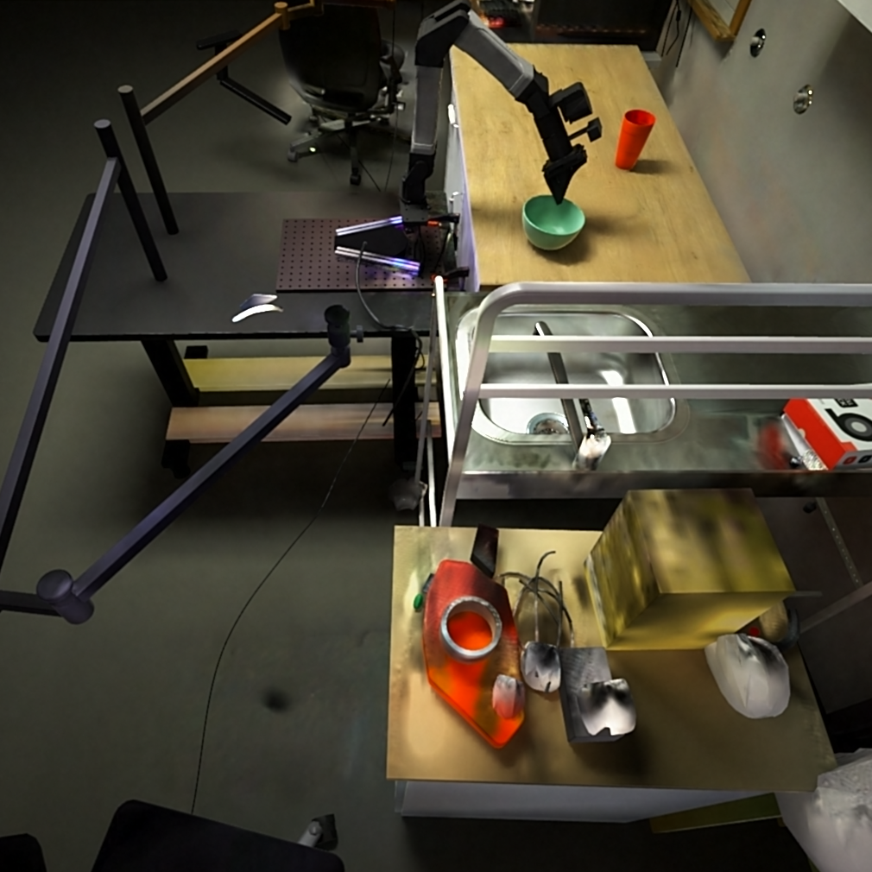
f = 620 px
Input: Is the chair at (347,61) or the red cup the nearer one?
Output: the red cup
Input: Test: the green bowl width greater than 0.3 ft? True or false?
Output: true
Input: What is the distance between the camera and the green bowl?
Output: 5.1 ft
